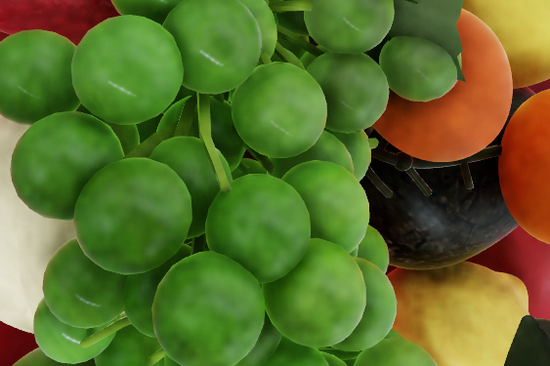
[request] How far does the hand have to reach forward to get level with pixel (41,73)?
A) 4.7 cm
B) 3.2 cm
[reply] B
[request] Compute the lateral displacement of pixel (41,73) from the center of the fingertips.
A) left: 3.0 cm
B) right: 3.0 cm
[reply] A
[request] How far should the end effector advance along its axis to be level with pixel (169,192)?
[reply] 1.1 cm
